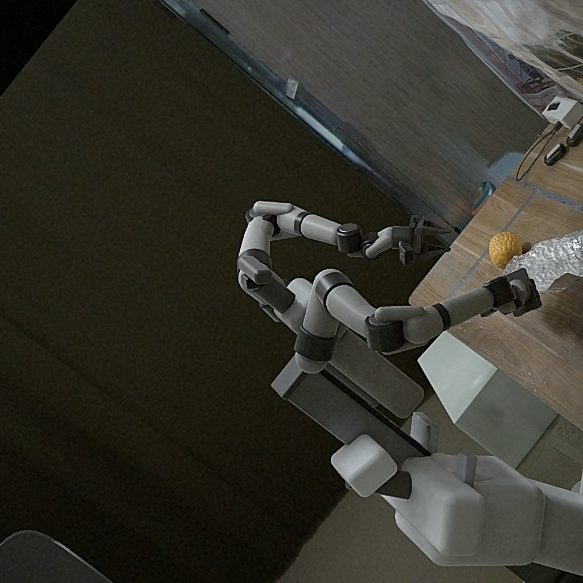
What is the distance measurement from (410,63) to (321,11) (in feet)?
1.249

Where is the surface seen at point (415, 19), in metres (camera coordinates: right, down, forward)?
(0.439, -0.962, 5.950)

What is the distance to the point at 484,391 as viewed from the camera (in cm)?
542.6

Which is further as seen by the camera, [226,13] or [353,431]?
[226,13]

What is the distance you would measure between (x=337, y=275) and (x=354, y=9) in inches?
85.73

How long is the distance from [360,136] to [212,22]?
683mm

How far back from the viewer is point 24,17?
2.817 metres

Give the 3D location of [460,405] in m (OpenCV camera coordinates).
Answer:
(0.549, 0.370, 5.456)

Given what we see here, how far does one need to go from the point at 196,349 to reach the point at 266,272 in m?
2.043

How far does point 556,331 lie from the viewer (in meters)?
4.120

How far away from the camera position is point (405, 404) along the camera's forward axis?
4181 millimetres

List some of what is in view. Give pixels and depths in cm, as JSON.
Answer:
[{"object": "yellow toy", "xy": [508, 247], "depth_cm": 444.9}, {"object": "white box", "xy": [569, 116], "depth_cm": 472.4}]

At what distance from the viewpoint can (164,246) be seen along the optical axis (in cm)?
589.5

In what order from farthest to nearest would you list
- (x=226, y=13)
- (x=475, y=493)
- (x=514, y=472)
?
1. (x=226, y=13)
2. (x=514, y=472)
3. (x=475, y=493)

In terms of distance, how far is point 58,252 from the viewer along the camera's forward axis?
580.7 cm

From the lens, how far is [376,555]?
5.876 meters

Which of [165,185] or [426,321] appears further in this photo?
[165,185]

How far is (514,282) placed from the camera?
3906 mm
